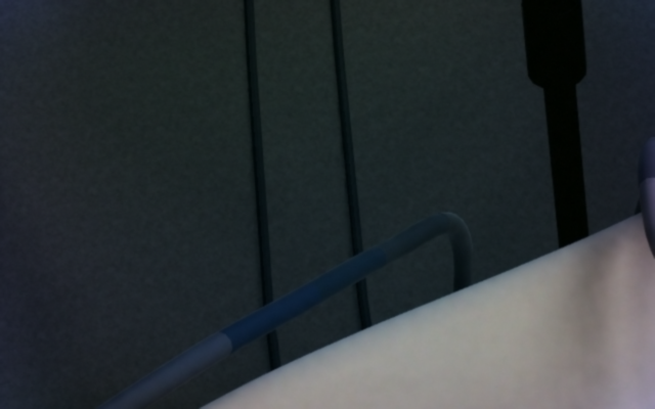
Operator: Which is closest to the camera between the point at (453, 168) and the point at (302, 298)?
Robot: the point at (302, 298)
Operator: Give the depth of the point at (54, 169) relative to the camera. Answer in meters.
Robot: 1.43 meters
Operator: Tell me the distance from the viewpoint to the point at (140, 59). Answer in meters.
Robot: 1.46 meters
